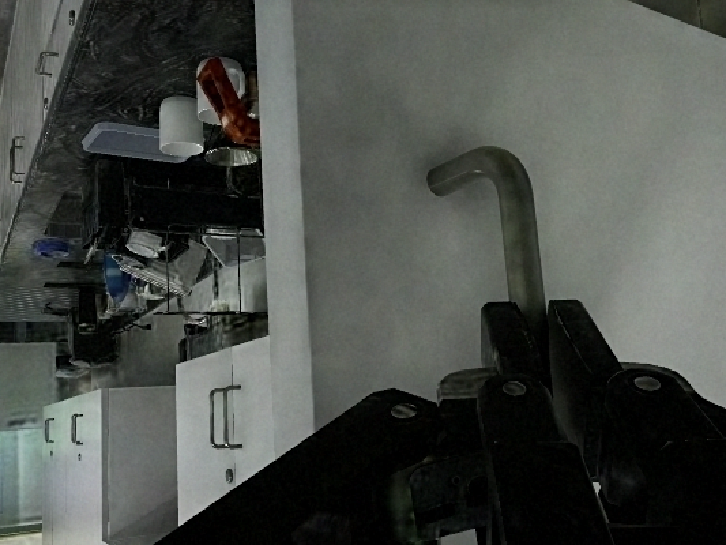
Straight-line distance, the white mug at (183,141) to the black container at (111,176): 14.6 inches.
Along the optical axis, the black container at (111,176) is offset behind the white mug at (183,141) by 11.7 inches.
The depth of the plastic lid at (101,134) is 63.0 inches.
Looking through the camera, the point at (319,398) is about 6.6 inches away.
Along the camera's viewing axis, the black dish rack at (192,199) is 70.4 inches out.
